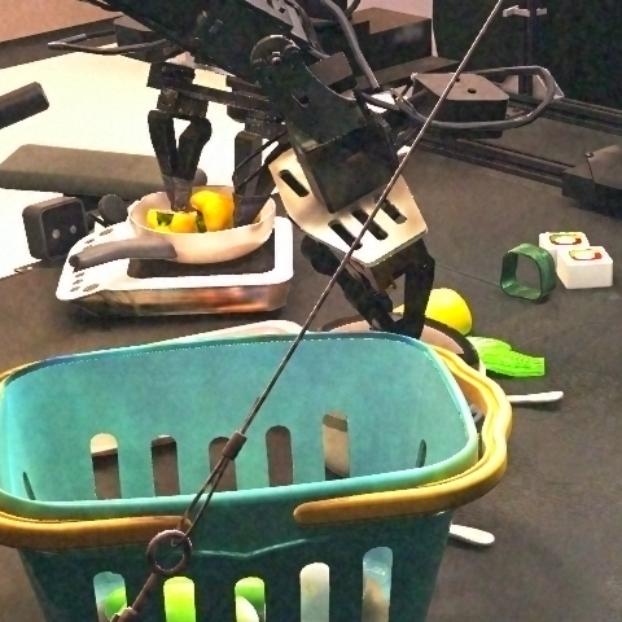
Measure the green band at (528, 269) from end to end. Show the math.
True size ≈ 4.4 cm
Edge pixels: (528, 243), (528, 300)
Size in the image = 300 − 243 = 57 px
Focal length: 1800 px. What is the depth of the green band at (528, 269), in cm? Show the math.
Depth = focal length × true size / size in the image = 1800 × 4.4 / 57 = 138.9 cm
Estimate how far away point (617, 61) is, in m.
1.802
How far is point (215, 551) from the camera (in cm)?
83.6
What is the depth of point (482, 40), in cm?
197.2
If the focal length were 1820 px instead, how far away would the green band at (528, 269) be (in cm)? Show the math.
Depth = focal length × true size / size in the image = 1820 × 4.4 / 57 = 140.5 cm
